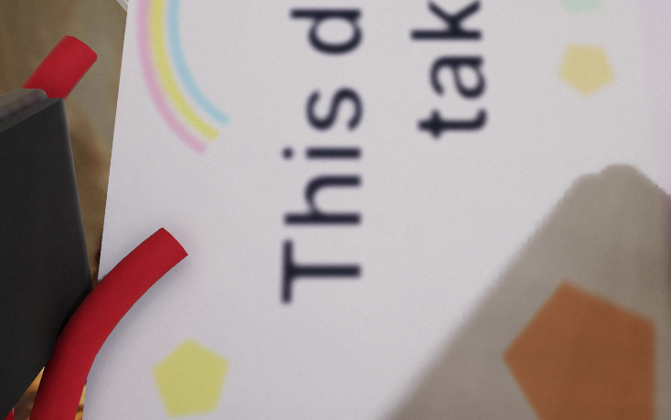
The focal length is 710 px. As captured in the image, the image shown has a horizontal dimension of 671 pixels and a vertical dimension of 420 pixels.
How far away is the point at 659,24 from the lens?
3.96 inches

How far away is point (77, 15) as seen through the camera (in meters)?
0.82

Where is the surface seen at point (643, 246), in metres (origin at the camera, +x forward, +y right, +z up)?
(0.093, 0.041, -0.005)

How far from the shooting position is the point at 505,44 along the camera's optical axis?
101 millimetres

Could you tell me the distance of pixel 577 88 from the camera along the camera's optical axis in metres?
0.10

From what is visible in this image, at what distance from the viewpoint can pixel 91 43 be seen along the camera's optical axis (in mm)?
864

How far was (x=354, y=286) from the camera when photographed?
9.4 centimetres

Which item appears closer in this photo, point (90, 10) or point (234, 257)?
point (234, 257)

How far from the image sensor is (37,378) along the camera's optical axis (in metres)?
0.41

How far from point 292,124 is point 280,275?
0.069 ft

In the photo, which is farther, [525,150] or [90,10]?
[90,10]

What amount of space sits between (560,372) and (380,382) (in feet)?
0.07

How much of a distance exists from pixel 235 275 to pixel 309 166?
1.8 cm

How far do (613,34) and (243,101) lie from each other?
2.14 inches

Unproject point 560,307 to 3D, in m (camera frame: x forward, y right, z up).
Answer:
(0.092, 0.029, -0.013)

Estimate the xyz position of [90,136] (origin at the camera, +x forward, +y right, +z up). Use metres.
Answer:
(0.895, -0.303, 0.091)

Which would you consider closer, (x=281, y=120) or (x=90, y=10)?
(x=281, y=120)

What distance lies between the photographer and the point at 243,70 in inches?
3.99

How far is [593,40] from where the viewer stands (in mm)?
100

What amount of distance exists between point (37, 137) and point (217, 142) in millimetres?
24

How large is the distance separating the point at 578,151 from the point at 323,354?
4.4 cm
